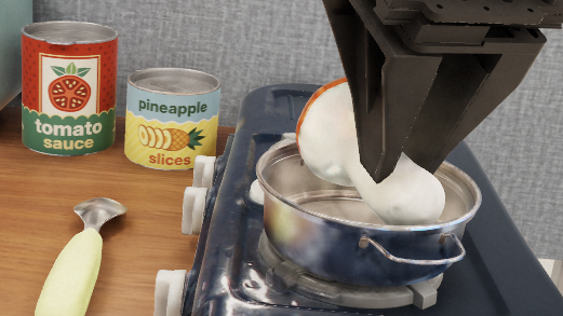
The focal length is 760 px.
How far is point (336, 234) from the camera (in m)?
0.296
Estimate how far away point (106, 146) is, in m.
0.549
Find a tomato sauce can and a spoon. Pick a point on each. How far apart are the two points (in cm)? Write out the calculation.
Tomato sauce can: at (63, 59), depth ~ 50.9 cm
Spoon: at (71, 277), depth ~ 35.2 cm
Difference in the image plane ~ 12.2 cm
Depth difference = 50.9 - 35.2 = 15.7 cm
Straight-line distance = sqrt(difference in the image plane**2 + depth difference**2) = sqrt(12.2**2 + 15.7**2) = 19.9 cm
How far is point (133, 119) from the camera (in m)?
0.525
